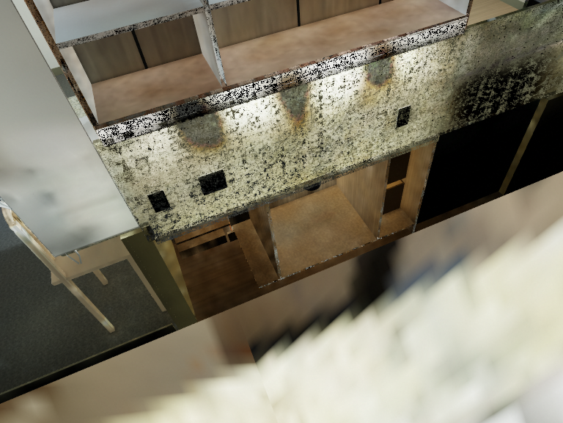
(1) Could you work out the distance between the surface at (x=246, y=78) and the surface at (x=226, y=232)? Tell me briefly.
Solution: That's roughly 1.65 metres.
(2) Is the surface at (x=226, y=232) nearer the camera than the surface at (x=451, y=103), or is it the reverse? Tell me briefly.
Solution: Going with the surface at (x=451, y=103).
(3) Looking at this photo, what's the depth of the surface at (x=160, y=25)? Tell me briefly.
Solution: Roughly 1.56 metres.
(4) For this image, is the camera closer to the surface at (x=380, y=149) or not, when compared with the surface at (x=371, y=35)?
Solution: No.
